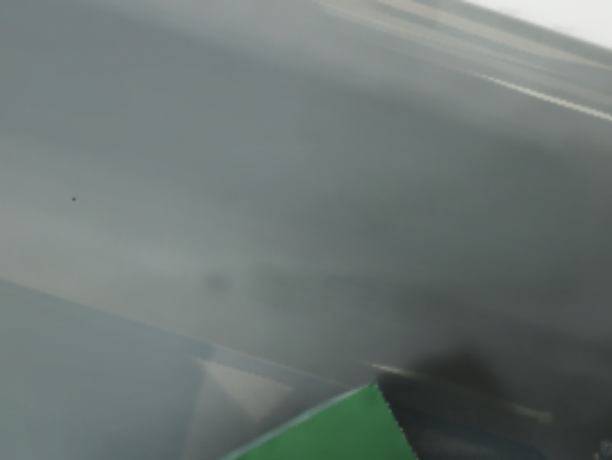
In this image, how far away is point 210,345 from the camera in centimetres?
16.7

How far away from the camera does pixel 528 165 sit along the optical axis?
0.123 m

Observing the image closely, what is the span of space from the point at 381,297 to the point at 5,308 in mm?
60

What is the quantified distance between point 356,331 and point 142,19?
71 mm

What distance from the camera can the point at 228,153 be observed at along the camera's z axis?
0.452 ft

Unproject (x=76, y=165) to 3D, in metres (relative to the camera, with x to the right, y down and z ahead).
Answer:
(-0.034, -0.010, 0.152)

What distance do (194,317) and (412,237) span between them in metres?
0.042

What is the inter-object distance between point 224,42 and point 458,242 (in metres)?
0.047

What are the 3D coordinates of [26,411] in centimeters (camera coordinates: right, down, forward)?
(-4.4, 2.9, 16.1)

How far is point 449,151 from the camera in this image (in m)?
0.124

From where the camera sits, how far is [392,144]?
4.96 inches

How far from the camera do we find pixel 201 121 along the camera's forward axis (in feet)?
0.434

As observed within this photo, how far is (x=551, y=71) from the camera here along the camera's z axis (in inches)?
4.45

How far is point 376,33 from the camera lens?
11.2 centimetres

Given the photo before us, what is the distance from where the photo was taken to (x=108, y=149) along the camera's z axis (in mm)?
145

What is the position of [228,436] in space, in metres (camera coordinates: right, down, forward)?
(-0.012, 0.033, 0.165)
